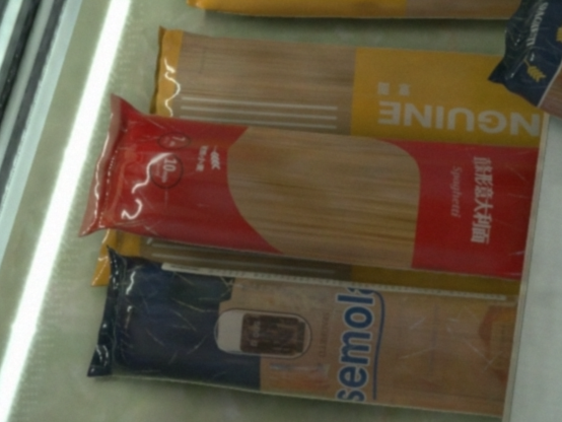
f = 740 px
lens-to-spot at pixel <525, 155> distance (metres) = 0.430
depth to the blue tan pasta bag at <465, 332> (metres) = 0.410
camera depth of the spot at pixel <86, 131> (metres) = 0.488
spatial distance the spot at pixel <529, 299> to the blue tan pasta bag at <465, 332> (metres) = 0.053
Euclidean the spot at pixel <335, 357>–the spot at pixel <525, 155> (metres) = 0.162
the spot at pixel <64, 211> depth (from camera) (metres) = 0.474
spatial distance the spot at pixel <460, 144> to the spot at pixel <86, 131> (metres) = 0.240
